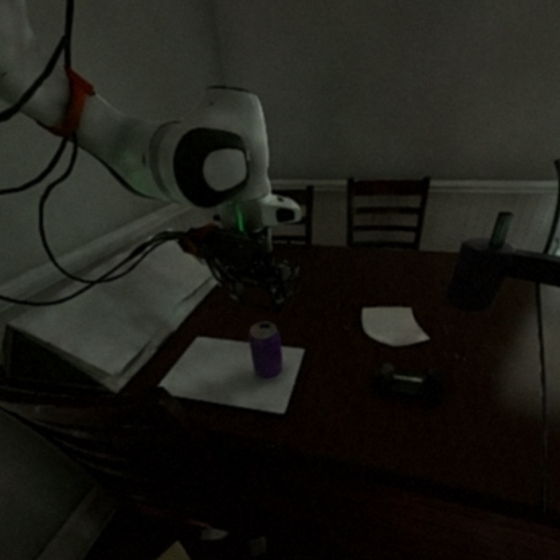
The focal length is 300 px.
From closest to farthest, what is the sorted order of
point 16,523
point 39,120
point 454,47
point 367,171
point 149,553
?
point 39,120 → point 16,523 → point 149,553 → point 454,47 → point 367,171

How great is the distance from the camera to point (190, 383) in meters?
0.660

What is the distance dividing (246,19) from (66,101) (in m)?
1.655

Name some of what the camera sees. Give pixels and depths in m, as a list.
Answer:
- white rectangular sheet (231, 375): 0.670 m
- purple soda can (262, 353): 0.606 m
- chair (160, 485): 0.761 m
- black holder (434, 378): 0.554 m
- white paper (395, 328): 0.779 m

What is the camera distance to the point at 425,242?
177.9 centimetres

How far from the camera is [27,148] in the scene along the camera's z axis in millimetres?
877

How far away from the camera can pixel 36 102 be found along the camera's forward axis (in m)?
0.337

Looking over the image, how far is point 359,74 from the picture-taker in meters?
1.572

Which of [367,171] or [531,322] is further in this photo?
[367,171]

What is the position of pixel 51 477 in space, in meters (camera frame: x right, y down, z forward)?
(-0.702, 0.631, 0.907)

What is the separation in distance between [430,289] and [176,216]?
1.105 meters

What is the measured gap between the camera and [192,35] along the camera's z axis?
1522 millimetres

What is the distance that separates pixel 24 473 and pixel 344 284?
111.2 cm

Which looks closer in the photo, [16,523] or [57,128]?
[57,128]

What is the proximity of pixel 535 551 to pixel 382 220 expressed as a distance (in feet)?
5.239

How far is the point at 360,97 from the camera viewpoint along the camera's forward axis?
63.26 inches

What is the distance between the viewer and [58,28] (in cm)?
96.0

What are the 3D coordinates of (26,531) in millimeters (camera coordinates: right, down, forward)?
(-736, 750, 836)
